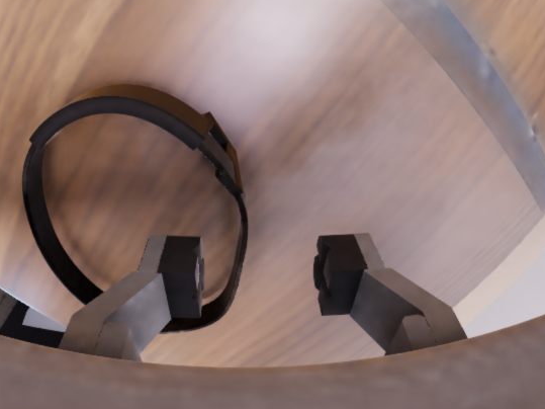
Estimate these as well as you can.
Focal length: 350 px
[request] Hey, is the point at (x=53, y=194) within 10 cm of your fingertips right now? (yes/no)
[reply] Yes.
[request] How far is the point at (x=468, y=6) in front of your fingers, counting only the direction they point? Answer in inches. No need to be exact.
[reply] Still 1 in.
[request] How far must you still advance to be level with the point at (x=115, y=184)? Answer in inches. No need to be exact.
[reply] Approx. 1 in.
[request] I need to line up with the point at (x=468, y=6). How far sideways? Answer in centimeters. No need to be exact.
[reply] Best guess: 7 cm to the right.
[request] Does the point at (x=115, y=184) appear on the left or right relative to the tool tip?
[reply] Hmm, left.
